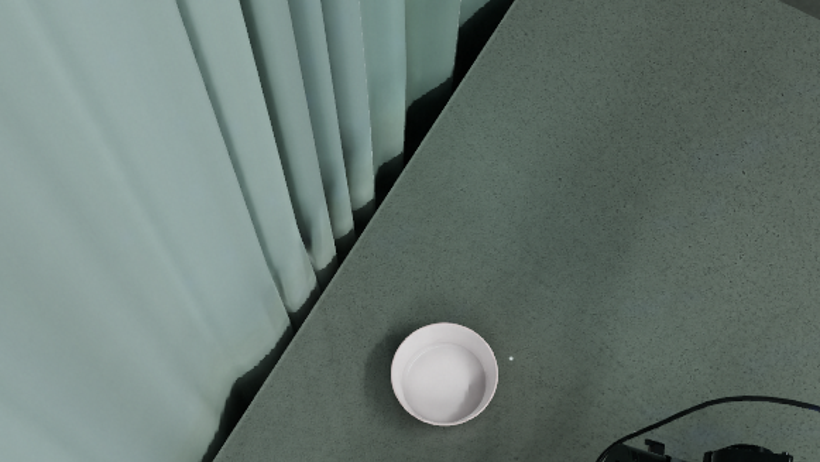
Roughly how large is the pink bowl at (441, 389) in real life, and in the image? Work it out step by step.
Physical span ~ 12.3 cm
Opposite edges: (391, 373), (498, 373)
Apparent span = 498 - 391 = 107 px
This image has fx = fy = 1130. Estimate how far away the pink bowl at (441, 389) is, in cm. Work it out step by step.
Depth = focal length * physical span / apparent span = 1130 * 12.3 / 107 = 129.9 cm
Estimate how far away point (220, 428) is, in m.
1.364
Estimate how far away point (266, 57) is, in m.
0.953
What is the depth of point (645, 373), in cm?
134.2
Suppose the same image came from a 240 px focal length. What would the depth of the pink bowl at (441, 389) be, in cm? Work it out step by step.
Depth = focal length * physical span / apparent span = 240 * 12.3 / 107 = 27.6 cm
